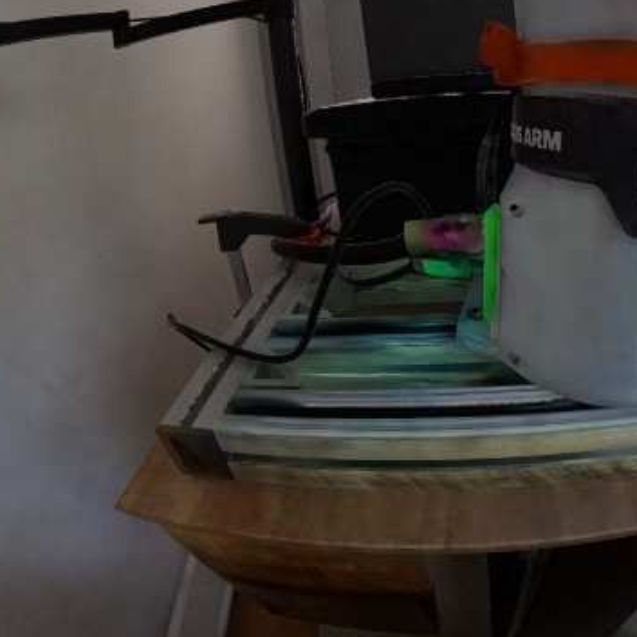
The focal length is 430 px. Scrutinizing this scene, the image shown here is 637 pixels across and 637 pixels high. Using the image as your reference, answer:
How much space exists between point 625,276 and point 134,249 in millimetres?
826

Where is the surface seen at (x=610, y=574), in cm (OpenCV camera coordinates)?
(17.0, 16.5, 18.8)

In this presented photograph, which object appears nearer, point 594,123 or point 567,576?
point 594,123

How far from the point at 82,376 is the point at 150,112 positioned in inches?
22.81

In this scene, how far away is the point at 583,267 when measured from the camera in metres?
0.16

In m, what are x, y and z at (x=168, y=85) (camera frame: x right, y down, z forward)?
(-0.393, -0.551, 0.909)

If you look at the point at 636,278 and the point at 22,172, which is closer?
the point at 636,278

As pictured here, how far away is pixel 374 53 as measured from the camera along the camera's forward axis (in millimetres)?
411

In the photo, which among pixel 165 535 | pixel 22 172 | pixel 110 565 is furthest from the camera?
pixel 165 535

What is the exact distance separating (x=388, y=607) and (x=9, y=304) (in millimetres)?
557

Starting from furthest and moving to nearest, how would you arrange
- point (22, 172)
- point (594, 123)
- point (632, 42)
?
1. point (22, 172)
2. point (594, 123)
3. point (632, 42)

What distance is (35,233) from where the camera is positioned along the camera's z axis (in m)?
0.53

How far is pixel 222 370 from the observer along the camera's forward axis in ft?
0.93

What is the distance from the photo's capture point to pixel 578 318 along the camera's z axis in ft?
0.55

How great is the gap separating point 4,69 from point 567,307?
0.71 meters

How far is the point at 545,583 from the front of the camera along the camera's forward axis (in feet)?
0.66

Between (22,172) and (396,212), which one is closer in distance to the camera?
(396,212)

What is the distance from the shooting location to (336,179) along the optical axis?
0.42 m

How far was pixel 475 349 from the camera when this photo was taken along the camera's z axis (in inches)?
9.11

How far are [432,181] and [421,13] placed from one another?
0.20m

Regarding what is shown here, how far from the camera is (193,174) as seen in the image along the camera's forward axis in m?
1.07

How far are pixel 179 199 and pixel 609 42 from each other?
1.01 metres

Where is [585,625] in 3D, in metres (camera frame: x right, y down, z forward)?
(0.200, 0.259, 0.238)
